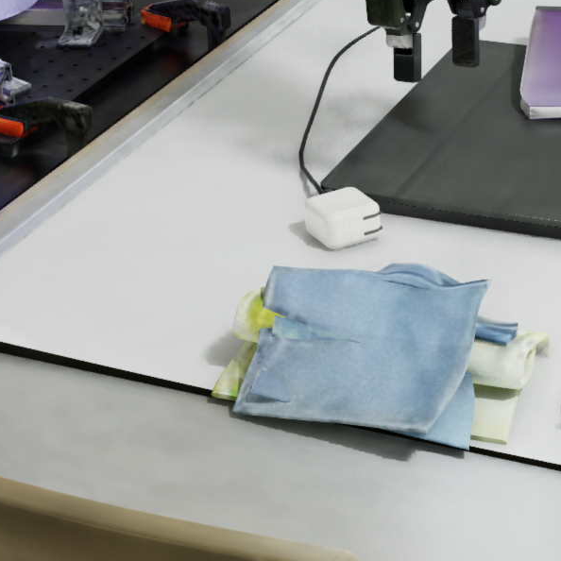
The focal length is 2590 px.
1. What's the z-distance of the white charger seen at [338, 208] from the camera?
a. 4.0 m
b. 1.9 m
b
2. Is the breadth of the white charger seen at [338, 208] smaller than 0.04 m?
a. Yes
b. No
b
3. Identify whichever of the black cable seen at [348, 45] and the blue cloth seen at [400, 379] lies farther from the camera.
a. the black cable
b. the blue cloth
a
